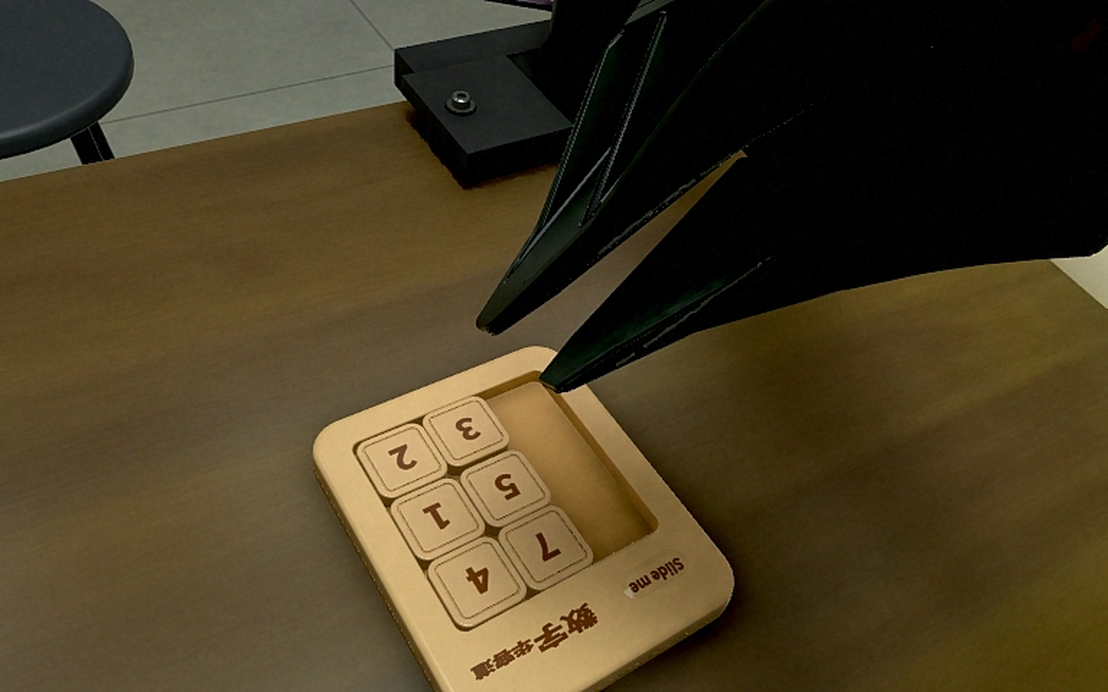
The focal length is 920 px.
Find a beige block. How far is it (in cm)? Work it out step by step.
Pixel: (440, 511)
Endpoints: (404, 538), (470, 500)
Apparent span = √((470 - 404)² + (538 - 500)²) = 76 px
Actual span ≈ 2.8 cm
Distance = focal length · actual span / apparent span = 920 · 2.8 / 76 = 33.9 cm
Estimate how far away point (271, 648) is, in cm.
30.4
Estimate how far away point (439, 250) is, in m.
0.442
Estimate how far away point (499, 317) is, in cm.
20.3
